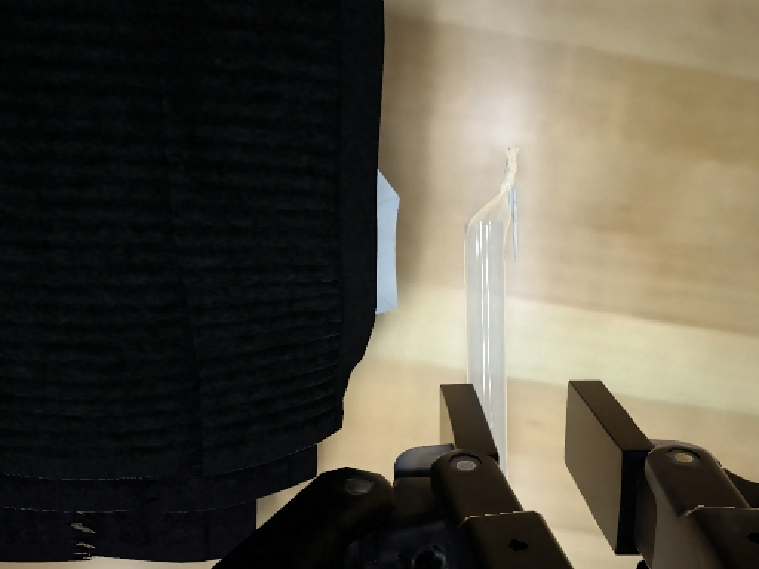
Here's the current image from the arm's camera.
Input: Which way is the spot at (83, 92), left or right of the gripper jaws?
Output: left
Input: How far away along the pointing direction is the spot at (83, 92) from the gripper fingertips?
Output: about 3 cm
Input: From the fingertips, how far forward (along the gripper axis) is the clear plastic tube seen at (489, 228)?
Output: about 5 cm
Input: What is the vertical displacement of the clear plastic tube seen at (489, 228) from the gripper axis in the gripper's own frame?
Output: 4 cm up
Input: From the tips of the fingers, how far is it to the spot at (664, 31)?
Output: about 13 cm
